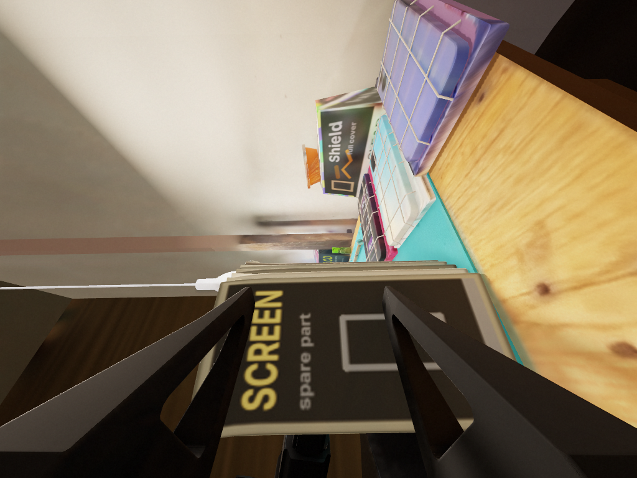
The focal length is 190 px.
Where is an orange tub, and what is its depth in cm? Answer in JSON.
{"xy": [315, 168], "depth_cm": 38.0}
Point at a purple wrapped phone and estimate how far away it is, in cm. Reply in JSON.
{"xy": [430, 79], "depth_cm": 13.5}
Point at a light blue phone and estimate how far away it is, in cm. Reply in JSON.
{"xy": [399, 220], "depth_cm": 20.2}
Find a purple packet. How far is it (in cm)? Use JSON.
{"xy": [479, 39], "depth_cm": 10.3}
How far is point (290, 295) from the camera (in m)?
0.112
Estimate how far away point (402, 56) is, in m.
0.178
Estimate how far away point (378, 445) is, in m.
0.390
